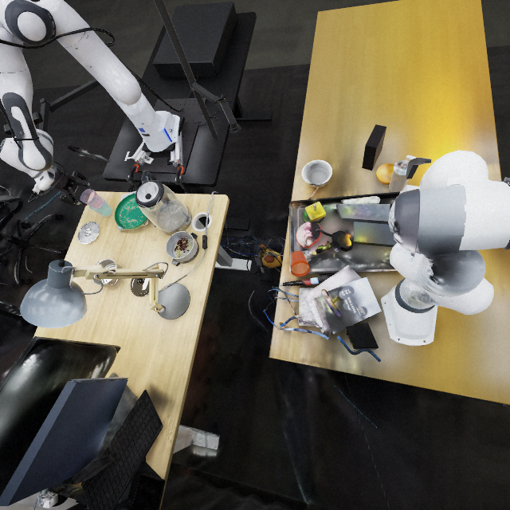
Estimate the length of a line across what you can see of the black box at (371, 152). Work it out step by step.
Real size ≈ 17.8 cm
Edge pixels: (368, 169), (378, 125)
Size in the image = √((378 − 368)² + (169 − 125)²) = 45 px
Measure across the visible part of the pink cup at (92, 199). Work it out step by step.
Real size ≈ 9.5 cm
Edge pixels: (82, 192), (100, 205)
Size in the image = √((100 − 82)² + (205 − 192)²) = 22 px
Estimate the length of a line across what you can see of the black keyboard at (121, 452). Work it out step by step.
Real size ≈ 12.8 cm
Edge pixels: (108, 443), (140, 464)
Size in the image = √((140 − 108)² + (464 − 443)²) = 38 px
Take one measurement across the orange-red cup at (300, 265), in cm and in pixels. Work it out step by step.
Real size ≈ 10.0 cm
Edge pixels: (300, 251), (300, 276)
Size in the image = 276 − 251 = 25 px
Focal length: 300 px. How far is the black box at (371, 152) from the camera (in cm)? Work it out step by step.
Distance from the camera = focal length × real size ÷ size in the image = 300 × 17.8 ÷ 45 = 118.7 cm
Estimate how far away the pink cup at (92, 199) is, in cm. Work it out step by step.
Distance from the camera = focal length × real size ÷ size in the image = 300 × 9.5 ÷ 22 = 129.5 cm
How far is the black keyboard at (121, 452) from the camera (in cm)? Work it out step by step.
Distance from the camera = focal length × real size ÷ size in the image = 300 × 12.8 ÷ 38 = 101.1 cm
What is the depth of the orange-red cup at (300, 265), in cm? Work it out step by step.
Distance from the camera = focal length × real size ÷ size in the image = 300 × 10.0 ÷ 25 = 120.0 cm
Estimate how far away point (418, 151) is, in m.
1.301
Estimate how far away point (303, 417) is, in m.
1.661
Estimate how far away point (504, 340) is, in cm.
98.8
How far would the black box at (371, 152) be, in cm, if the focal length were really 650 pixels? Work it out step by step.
Distance from the camera = focal length × real size ÷ size in the image = 650 × 17.8 ÷ 45 = 257.1 cm
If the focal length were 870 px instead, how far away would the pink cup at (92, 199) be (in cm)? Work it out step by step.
Distance from the camera = focal length × real size ÷ size in the image = 870 × 9.5 ÷ 22 = 375.7 cm
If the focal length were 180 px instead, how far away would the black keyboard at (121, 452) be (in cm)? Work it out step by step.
Distance from the camera = focal length × real size ÷ size in the image = 180 × 12.8 ÷ 38 = 60.6 cm
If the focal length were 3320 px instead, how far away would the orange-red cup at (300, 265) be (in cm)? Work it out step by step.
Distance from the camera = focal length × real size ÷ size in the image = 3320 × 10.0 ÷ 25 = 1328.0 cm
